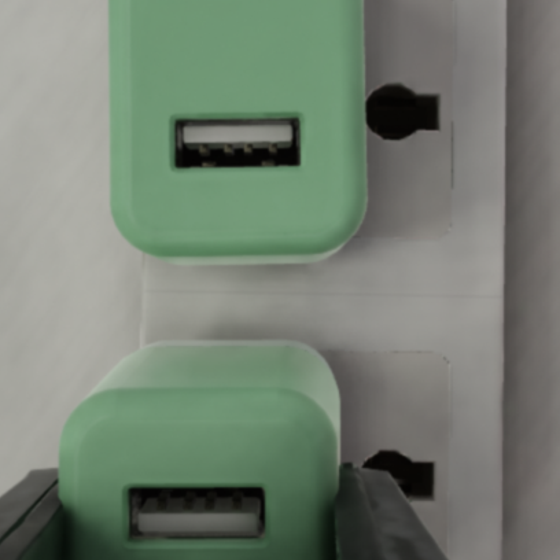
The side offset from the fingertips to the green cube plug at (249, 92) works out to 0.4 cm to the right.
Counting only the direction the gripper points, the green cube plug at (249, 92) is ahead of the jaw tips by 2.4 cm.
